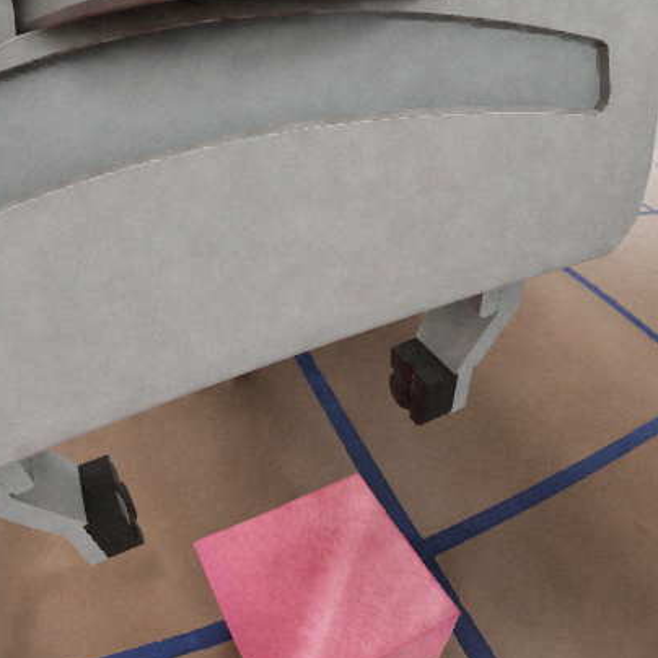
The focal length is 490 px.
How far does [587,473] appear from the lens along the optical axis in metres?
0.217

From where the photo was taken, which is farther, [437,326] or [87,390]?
[437,326]

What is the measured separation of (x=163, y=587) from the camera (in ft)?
0.604

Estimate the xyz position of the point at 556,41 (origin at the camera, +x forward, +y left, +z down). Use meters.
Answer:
(0.072, -0.039, -0.053)

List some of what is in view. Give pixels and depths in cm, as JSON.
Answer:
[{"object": "pink cube", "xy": [344, 611], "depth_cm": 11.9}]

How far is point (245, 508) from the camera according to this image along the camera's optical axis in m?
0.216

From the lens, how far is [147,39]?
4.9cm

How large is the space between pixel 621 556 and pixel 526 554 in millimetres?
47

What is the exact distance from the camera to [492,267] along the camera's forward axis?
0.092m

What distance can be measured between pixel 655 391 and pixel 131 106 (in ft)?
1.034

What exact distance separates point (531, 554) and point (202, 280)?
0.623ft

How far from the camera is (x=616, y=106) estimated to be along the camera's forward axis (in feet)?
0.274

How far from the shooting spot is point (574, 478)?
0.216 meters

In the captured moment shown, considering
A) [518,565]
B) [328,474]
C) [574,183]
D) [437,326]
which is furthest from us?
[328,474]

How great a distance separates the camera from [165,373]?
0.071 meters

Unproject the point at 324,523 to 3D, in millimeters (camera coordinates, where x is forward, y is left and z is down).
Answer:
(143, 2, 59)

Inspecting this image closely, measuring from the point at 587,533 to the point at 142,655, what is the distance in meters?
0.203

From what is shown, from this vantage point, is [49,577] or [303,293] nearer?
[303,293]
